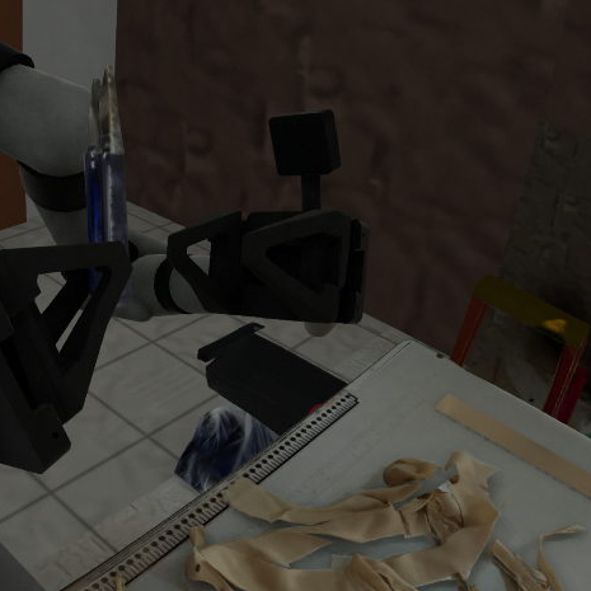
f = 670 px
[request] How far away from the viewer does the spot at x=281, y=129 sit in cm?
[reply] It's about 44.1 centimeters away.
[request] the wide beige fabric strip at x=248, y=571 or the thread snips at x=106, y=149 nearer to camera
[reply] Pretty sure it's the thread snips.
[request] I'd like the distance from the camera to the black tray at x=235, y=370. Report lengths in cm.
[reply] The camera is 96.2 centimeters from the black tray at x=235, y=370.
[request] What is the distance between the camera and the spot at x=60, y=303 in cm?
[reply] The camera is 27.3 centimeters from the spot at x=60, y=303.
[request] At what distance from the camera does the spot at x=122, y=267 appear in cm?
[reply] Estimated at 27.4 centimeters.
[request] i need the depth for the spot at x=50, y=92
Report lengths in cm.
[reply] Depth: 49.9 centimeters.
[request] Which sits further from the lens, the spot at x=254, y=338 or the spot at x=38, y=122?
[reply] I'd go with the spot at x=254, y=338.
